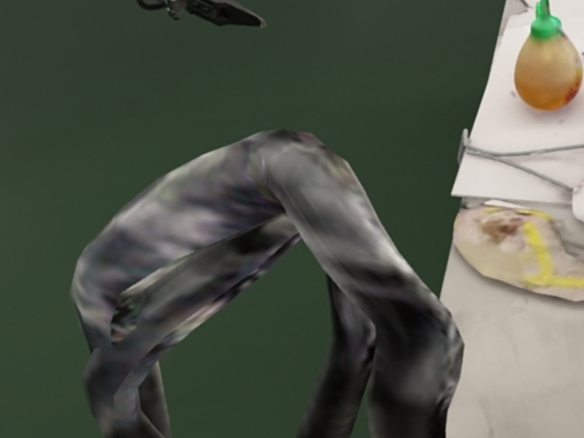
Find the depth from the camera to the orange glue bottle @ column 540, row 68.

0.638 m.

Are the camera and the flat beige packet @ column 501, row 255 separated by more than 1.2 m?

No.

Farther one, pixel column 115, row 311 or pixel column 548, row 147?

Pixel column 548, row 147.

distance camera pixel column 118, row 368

0.204 m.

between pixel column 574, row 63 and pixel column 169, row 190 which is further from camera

Pixel column 574, row 63.

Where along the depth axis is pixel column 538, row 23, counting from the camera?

0.632 m.

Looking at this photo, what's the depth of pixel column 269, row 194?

0.166 m.

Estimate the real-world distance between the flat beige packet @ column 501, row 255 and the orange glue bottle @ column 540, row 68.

0.201 m.

